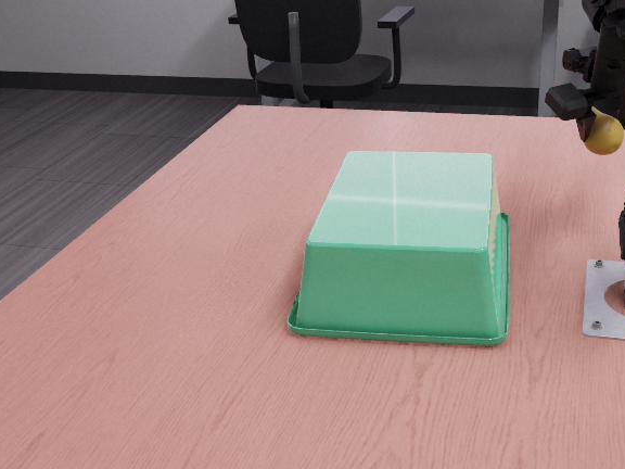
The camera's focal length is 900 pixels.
As seen in the photo, which lies farther from the camera: the yellow pear at (607, 141) or the green plastic bin at (384, 263)?
=> the yellow pear
How far back from the lens is the surface at (496, 218)? Roughly is fine.
=> 1.3m
Give me the depth of the surface at (263, 328). Roughly is fine.
=> 1.2m
